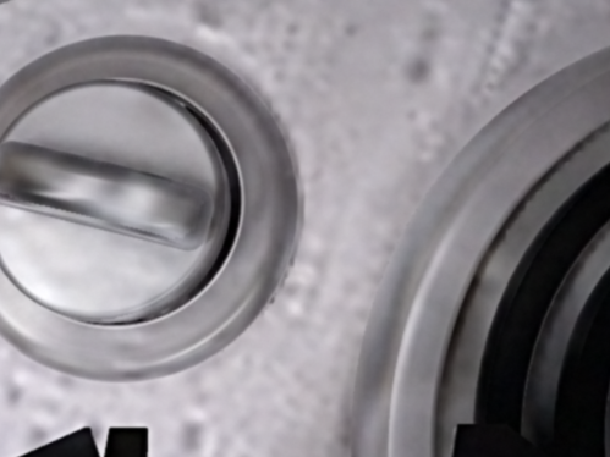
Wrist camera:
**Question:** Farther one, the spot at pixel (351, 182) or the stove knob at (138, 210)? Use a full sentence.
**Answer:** Checking the spot at pixel (351, 182) against the stove knob at (138, 210), the farther from the camera turns out to be the spot at pixel (351, 182).

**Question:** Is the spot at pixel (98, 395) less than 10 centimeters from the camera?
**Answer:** No

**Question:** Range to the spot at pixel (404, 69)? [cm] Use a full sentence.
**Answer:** Looking through the camera, the spot at pixel (404, 69) is about 15 centimeters away.

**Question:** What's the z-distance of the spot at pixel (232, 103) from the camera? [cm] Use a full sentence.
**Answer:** By my estimate, the spot at pixel (232, 103) is 15 centimeters from the camera.

